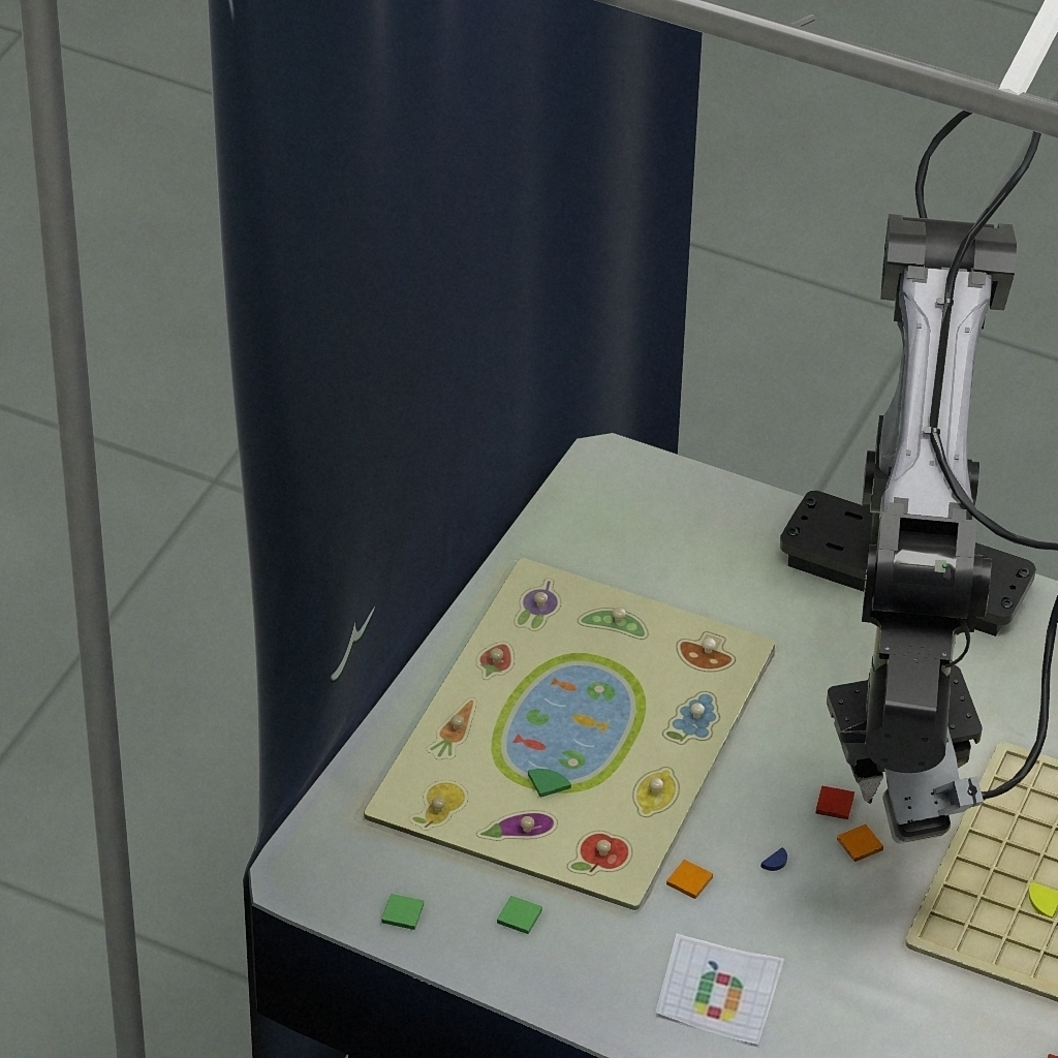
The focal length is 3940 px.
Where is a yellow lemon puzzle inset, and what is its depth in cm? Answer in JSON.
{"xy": [661, 795], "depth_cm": 301.5}
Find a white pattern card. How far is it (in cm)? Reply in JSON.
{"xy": [745, 988], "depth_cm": 288.8}
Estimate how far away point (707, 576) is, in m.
3.19
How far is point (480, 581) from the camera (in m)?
3.18
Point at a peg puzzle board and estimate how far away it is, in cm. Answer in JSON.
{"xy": [618, 695], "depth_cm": 308.8}
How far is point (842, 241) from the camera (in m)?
4.64
